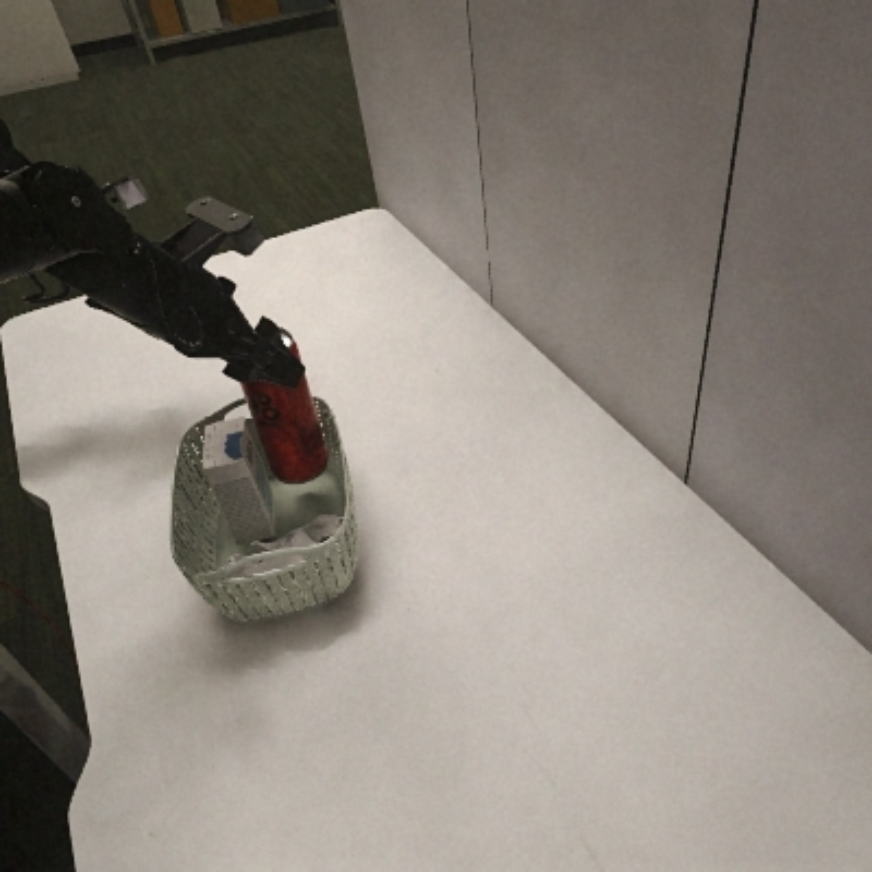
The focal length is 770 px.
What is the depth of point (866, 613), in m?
0.619
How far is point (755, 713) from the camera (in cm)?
60.1
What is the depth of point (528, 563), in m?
0.724
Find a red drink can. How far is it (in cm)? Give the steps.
Location: (275, 428)
Endpoints: (259, 437), (317, 417)
Size in pixels = sqrt((317 - 259)^2 + (437 - 417)^2) = 61 px
True size ≈ 5.5 cm
Distance from the camera = focal length * true size / size in pixels = 770 * 5.5 / 61 = 69.4 cm
